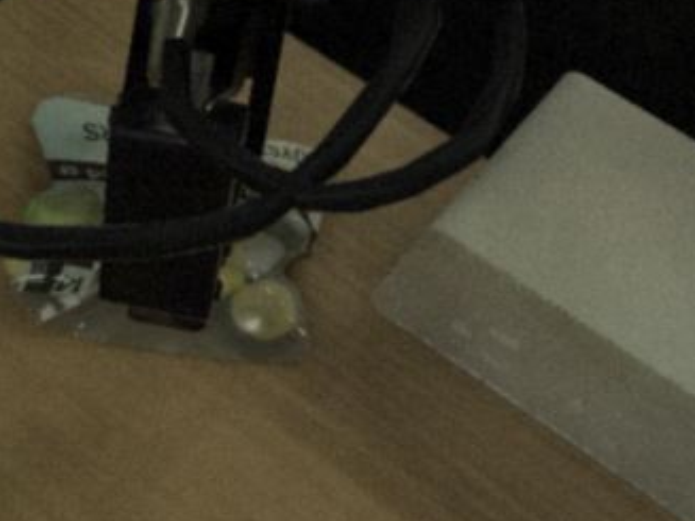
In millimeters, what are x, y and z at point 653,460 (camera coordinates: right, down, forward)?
(83, 54, 399)

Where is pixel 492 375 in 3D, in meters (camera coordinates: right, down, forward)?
(0.042, 0.033, 0.420)

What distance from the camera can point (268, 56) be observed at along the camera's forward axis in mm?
335

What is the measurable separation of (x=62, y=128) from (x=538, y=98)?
1.11 m

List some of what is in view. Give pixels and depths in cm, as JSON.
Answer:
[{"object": "white box", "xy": [653, 360], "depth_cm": 37.3}]

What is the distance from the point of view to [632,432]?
39.6 cm

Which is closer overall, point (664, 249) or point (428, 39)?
point (428, 39)

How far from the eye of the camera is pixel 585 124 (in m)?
0.41

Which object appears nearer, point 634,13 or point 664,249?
point 664,249

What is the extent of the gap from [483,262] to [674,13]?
4.245 ft

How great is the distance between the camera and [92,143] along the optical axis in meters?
0.45

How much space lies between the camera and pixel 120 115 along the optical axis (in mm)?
294

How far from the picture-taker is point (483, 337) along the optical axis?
16.13 inches

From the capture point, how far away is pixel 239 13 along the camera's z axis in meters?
0.31

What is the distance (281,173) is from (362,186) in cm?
1.2

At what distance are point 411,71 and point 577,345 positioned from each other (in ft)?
0.56

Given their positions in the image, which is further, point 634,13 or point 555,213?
point 634,13

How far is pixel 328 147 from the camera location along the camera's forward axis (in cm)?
21.9
